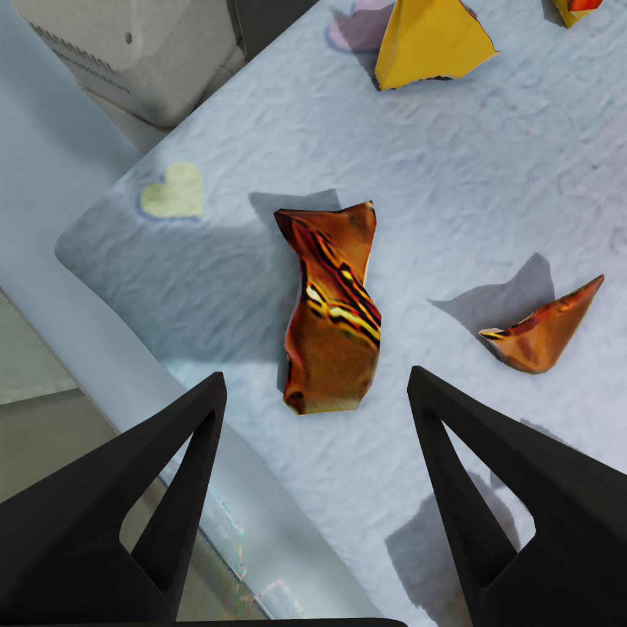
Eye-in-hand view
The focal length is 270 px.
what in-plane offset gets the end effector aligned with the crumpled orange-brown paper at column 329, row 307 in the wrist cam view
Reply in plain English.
0.7 centimeters right and 1.8 centimeters up.

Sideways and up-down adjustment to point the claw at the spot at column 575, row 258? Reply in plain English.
Just 16.3 centimeters right and 2.5 centimeters up.

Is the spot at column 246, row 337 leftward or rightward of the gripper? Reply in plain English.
Left.

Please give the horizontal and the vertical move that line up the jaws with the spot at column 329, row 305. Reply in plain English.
Go 0.7 centimeters right and 1.8 centimeters up.

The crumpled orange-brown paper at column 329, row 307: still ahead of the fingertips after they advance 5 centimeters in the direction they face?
No

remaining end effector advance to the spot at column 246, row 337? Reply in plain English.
5.3 centimeters.

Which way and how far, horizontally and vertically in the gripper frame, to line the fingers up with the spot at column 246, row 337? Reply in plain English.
It's 4.2 centimeters left and 1.6 centimeters down.

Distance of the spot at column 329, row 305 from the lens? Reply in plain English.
The depth is 13.0 centimeters.

